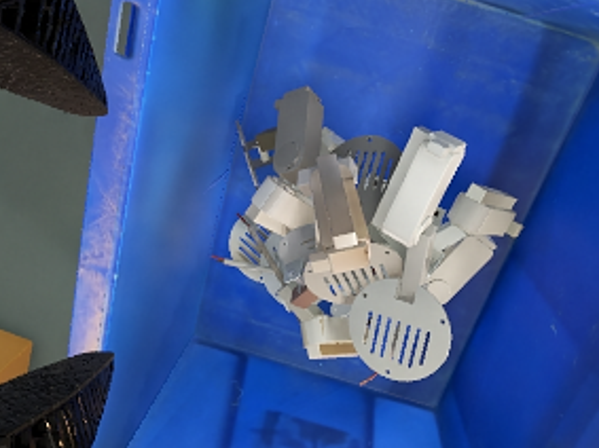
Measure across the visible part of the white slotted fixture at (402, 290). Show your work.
Physical size ~ 17.8 cm
Opposite edges: (396, 380), (415, 126)
Apparent size = sqrt((415 - 396)**2 + (380 - 126)**2) = 255 px
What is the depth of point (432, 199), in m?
0.331
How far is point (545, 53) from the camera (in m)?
0.401
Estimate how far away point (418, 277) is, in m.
0.366
